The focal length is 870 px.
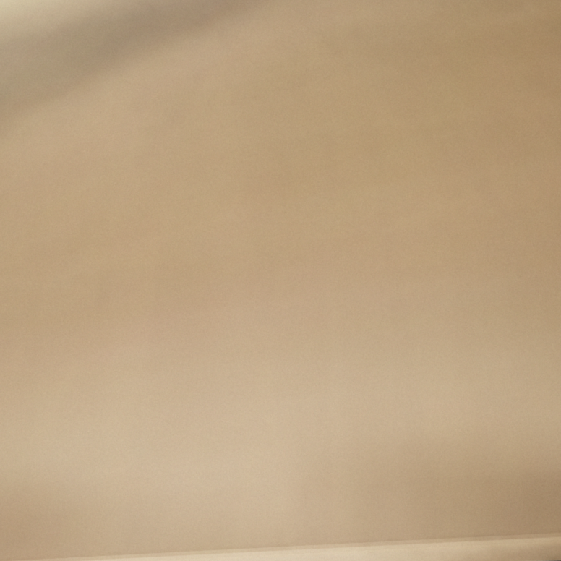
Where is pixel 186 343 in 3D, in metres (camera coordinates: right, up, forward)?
(-0.008, -0.006, 0.077)

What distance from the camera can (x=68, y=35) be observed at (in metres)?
0.134

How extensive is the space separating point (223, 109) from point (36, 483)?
0.171ft

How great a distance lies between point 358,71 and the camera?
0.337 ft

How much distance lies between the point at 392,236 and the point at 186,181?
27 millimetres

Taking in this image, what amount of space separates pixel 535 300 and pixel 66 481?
40 millimetres

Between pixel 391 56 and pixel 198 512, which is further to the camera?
pixel 391 56

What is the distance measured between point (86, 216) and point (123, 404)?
0.030 metres

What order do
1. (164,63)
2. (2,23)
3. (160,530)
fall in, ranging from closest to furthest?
(160,530) → (164,63) → (2,23)

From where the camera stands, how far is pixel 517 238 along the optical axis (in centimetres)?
7.5

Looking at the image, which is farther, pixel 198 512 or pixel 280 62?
pixel 280 62

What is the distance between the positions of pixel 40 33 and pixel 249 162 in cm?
6.1

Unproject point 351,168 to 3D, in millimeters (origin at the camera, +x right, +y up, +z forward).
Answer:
(7, 12, 89)

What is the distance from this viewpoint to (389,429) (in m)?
0.065

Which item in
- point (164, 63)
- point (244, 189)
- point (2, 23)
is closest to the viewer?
point (244, 189)

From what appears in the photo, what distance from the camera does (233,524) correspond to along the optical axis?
0.062 m

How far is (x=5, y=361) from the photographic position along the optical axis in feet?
0.270

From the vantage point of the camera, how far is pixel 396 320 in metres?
0.072

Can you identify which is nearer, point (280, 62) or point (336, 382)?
point (336, 382)

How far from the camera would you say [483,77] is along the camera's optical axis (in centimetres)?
9.4

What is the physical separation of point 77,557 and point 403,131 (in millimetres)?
53

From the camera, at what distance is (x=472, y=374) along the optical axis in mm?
66

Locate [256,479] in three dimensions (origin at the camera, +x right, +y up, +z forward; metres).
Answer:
(-0.002, -0.015, 0.065)
